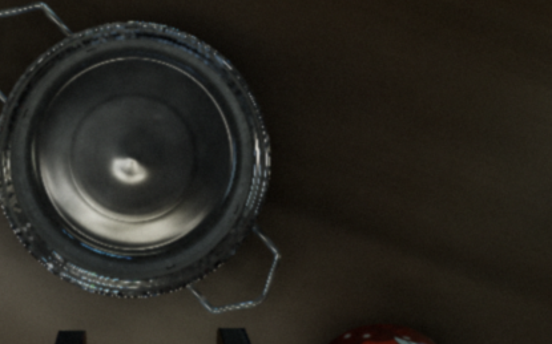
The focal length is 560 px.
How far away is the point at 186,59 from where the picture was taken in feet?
0.70

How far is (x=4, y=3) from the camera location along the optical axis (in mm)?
204

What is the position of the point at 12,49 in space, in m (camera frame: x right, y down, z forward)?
(-0.106, -0.050, 0.207)

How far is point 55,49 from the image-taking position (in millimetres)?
183

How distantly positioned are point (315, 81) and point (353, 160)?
1.41 inches

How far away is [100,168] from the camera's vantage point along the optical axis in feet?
0.72

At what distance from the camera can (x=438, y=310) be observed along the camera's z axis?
10.29 inches

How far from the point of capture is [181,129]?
22.5 centimetres

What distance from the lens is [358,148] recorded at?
9.61 inches

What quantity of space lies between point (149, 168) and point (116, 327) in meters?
0.07

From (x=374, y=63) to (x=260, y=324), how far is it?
11.8 centimetres

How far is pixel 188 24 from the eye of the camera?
0.22 meters

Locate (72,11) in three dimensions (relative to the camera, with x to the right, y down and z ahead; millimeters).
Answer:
(-81, -64, 211)
